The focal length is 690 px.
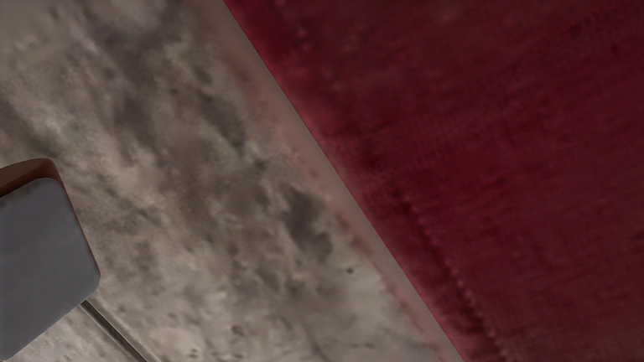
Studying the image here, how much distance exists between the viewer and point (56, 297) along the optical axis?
0.378 feet

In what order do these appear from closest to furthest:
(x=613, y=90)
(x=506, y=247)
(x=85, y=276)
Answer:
(x=85, y=276) < (x=613, y=90) < (x=506, y=247)

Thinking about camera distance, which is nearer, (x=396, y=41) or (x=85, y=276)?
(x=85, y=276)

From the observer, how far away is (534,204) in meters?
0.164

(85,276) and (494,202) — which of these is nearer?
(85,276)

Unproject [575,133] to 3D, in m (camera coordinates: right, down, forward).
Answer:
(0.057, -0.011, 0.154)

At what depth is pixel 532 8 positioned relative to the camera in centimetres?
14.2

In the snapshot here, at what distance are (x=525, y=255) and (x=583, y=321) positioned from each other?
0.026m

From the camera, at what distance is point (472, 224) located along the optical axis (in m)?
0.169

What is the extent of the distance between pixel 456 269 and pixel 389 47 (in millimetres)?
61

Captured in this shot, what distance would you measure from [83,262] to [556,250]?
111mm

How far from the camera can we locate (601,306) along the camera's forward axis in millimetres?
176

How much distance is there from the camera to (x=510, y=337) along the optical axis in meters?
0.185

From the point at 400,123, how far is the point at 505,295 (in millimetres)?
55

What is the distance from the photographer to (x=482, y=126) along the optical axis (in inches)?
6.16

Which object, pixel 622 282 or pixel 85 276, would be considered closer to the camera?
pixel 85 276

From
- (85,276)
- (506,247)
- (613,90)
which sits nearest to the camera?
(85,276)

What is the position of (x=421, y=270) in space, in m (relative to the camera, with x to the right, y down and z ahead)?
(0.026, 0.023, 0.178)

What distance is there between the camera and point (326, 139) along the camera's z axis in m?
0.163

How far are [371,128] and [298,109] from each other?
0.057 feet

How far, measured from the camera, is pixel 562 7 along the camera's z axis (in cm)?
14.2

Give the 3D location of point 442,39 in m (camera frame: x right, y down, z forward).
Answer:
(0.026, -0.030, 0.148)
